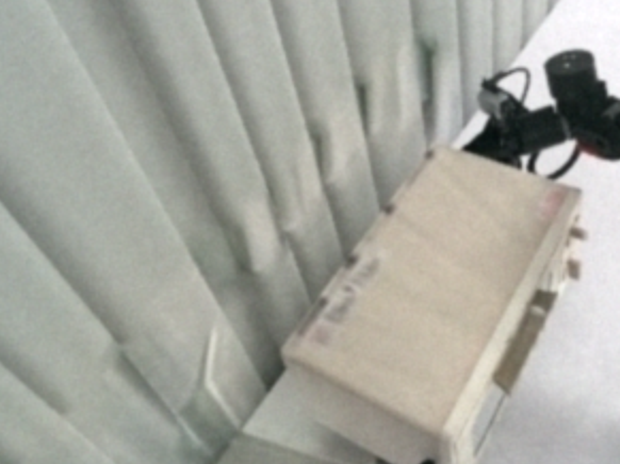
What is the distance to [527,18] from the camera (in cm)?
126.5

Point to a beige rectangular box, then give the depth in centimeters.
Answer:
(439, 243), 79.6 centimeters

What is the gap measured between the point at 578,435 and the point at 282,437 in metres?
0.37

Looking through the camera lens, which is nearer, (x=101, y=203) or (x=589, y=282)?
(x=101, y=203)

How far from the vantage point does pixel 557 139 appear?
34.44 inches

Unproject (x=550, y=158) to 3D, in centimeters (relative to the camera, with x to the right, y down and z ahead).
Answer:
(40.9, -12.4, 110.2)

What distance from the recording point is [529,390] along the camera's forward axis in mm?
878

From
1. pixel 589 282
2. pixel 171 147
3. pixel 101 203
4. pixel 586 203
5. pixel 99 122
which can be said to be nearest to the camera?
pixel 99 122

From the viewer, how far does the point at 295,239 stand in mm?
881

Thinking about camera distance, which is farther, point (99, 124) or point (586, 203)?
point (586, 203)

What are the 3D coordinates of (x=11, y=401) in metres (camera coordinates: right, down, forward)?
(-0.242, 0.136, 0.613)

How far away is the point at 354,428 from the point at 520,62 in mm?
803

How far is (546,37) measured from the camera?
1.29 metres

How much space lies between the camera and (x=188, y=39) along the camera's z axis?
60.2 centimetres

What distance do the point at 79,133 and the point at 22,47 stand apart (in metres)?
0.09

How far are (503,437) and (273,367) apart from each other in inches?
13.24

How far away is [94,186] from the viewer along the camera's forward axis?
23.17 inches

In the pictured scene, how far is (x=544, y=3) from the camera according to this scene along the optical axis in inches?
51.32
